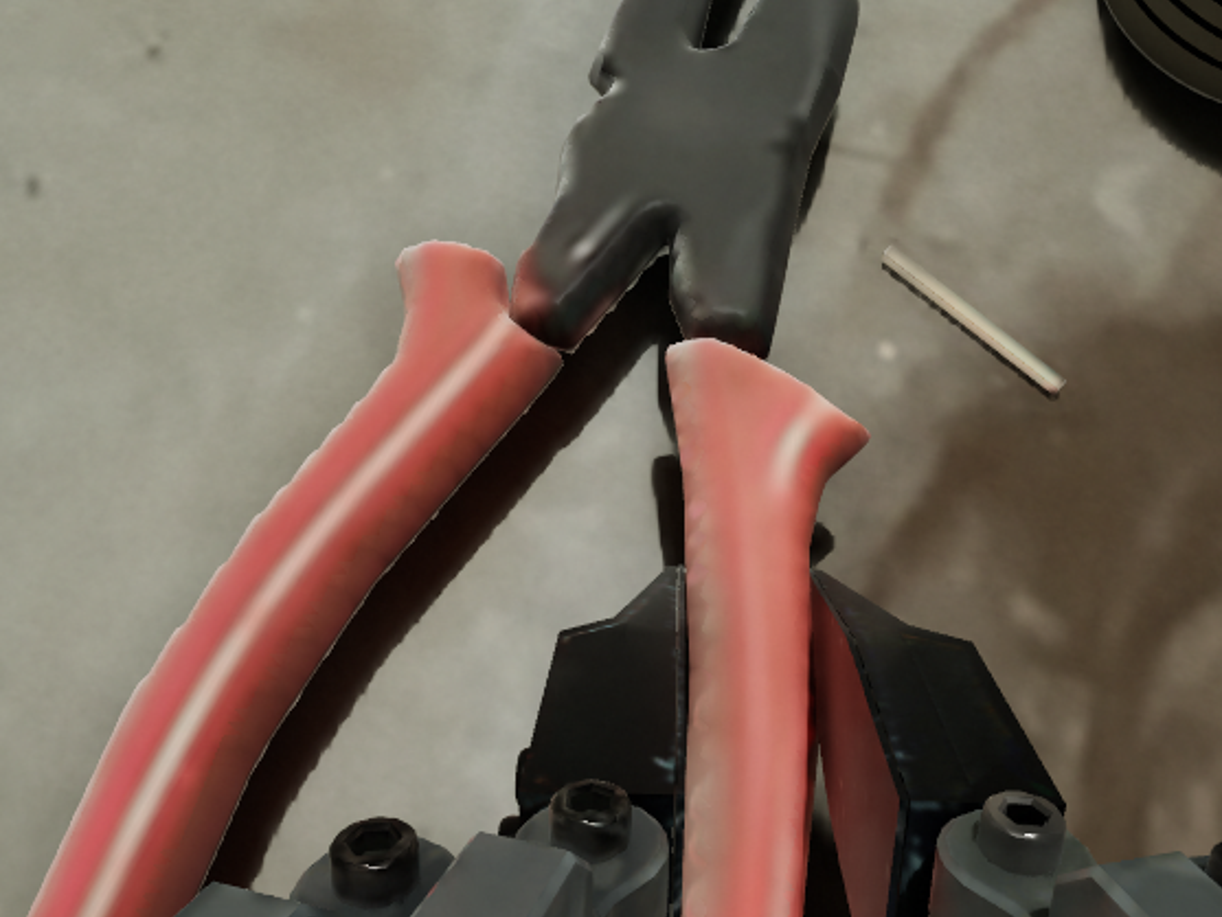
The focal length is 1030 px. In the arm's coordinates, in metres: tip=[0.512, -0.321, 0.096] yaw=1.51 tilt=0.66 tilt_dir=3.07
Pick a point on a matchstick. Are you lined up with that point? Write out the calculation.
Matchstick: pixel (964, 312)
Going straight down, the gripper lands at: (734, 610)
Error right in the image: about 0.035 m
Error up in the image: about 0.047 m
Image right, in the arm's axes = (cos(yaw), sin(yaw)) = (cos(1.51), sin(1.51)) = (0.061, 0.998)
Image up, in the arm's axes = (-sin(yaw), cos(yaw)) = (-0.998, 0.061)
Move = error right * image right + error up * image up = 0.035 * (0.061, 0.998) + 0.047 * (-0.998, 0.061) = (-0.045, 0.038) m
New position = tip + move = (0.512, -0.321) + (-0.045, 0.038) = (0.467, -0.283) m
Length of the move = sqrt((-0.045)^2 + 0.038^2) = 0.059 m
Lined up (within 0.02 m)? 0.059 >= 0.02, so no
